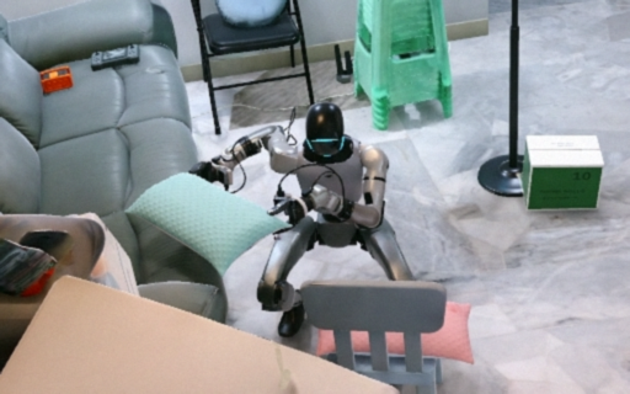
Q: Where along the depth axis is the dark grey block at 101,62, counting from the camera?
(A) 1.45 m (B) 2.52 m (C) 7.64 m (D) 4.39 m
A: (D) 4.39 m
Q: Next, the distance between the folding chair at 215,27 and the dark grey block at 101,62.
(A) 0.57 m (B) 0.31 m (C) 0.17 m
A: (A) 0.57 m
Q: The fan at 507,181 vs the blue chair at 354,313: is the first one nearer the camera?
(A) Yes (B) No
A: (B) No
Q: Give me the depth of the carton at 564,164.
(A) 7.67 m (B) 4.01 m
A: (B) 4.01 m
